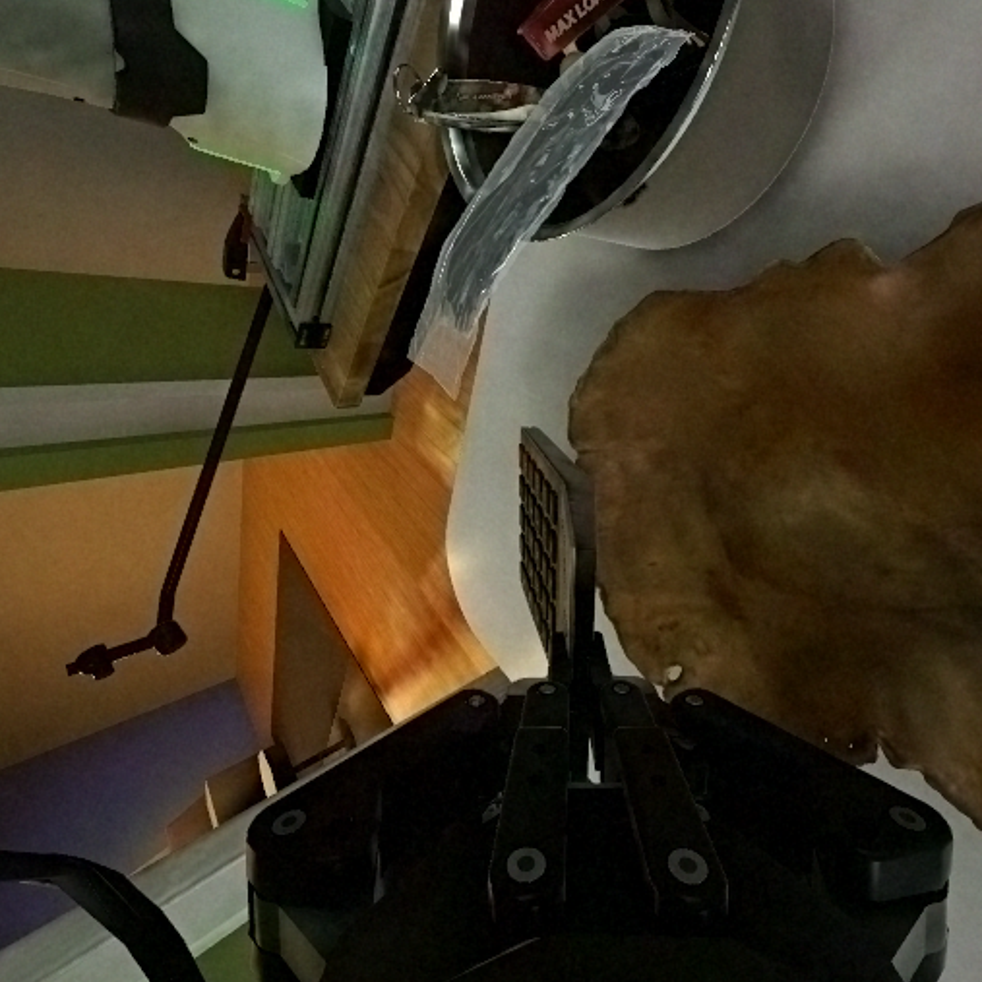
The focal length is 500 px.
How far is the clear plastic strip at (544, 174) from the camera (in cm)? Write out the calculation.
Real span ≈ 18.5 cm
Endpoints: (420, 365), (643, 25)
Apparent span = √((643 - 420)² + (365 - 25)²) = 407 px
Depth = focal length · real span / apparent span = 500 · 18.5 / 407 = 22.7 cm
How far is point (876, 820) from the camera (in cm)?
9.0
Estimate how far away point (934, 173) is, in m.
0.20
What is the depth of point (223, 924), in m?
0.65
